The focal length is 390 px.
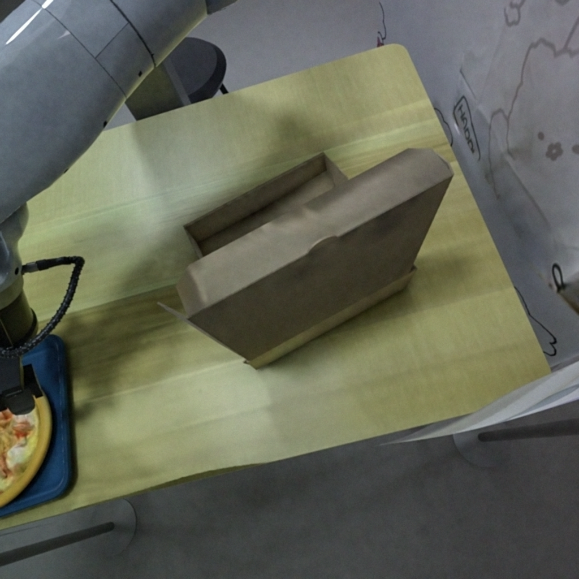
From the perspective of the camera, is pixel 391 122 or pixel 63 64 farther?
pixel 391 122

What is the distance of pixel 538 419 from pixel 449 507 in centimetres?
34.6

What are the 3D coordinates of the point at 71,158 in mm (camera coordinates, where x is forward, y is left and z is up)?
(288, 162, 98)

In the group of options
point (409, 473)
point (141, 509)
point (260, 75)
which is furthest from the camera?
point (260, 75)

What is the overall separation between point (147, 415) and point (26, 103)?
0.375 metres

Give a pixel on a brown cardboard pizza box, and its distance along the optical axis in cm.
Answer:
[297,265], 28.3 cm

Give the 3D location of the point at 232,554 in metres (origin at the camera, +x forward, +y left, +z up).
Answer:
(1.067, 0.157, -0.732)

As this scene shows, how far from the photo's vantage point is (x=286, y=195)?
0.592 meters

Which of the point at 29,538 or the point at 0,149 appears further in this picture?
the point at 29,538

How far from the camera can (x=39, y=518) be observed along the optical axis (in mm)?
470

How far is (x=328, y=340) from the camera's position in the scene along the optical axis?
0.497 meters

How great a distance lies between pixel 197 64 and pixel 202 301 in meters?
1.158

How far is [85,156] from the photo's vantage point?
27.54 inches

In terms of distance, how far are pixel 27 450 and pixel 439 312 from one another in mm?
545

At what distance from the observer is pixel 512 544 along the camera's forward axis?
977 millimetres

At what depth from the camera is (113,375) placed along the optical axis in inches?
20.74

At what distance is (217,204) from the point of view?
2.001 feet

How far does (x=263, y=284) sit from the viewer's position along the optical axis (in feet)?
0.925
